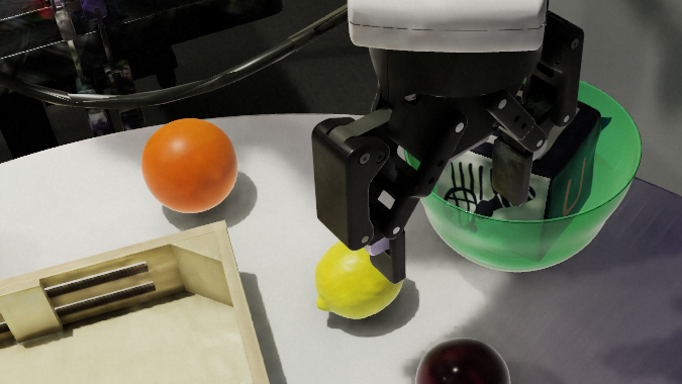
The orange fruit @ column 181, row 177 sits sixty-two centimetres from the camera.
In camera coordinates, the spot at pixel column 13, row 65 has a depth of eighty centimetres.
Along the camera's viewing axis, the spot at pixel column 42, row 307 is fifty-seven centimetres out.
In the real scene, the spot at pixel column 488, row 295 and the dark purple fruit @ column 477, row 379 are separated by eleven centimetres, point to point.
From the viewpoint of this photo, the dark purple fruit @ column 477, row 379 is forty-nine centimetres away.
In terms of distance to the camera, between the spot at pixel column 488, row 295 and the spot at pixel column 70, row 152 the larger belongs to the spot at pixel column 70, row 152.
